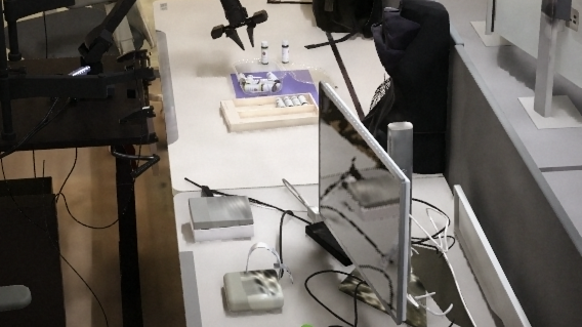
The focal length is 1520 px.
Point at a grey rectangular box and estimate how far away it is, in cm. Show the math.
Position in the image: (226, 205)
Endpoints: (190, 214), (250, 207)
Size in the image = sqrt((250 - 190)^2 + (214 - 207)^2) = 60 px
Real size: about 16.2 cm
Distance from the camera = focal length * real size / size in the image = 1520 * 16.2 / 60 = 410.4 cm
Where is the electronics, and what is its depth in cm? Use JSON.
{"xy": [267, 290], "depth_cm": 361.8}
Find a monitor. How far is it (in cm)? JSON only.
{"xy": [347, 190], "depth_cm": 359.3}
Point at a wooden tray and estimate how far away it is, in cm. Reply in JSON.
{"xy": [255, 110], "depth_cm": 462.9}
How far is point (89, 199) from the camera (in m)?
5.75
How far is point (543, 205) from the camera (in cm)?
327.1
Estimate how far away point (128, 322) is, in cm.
482.7
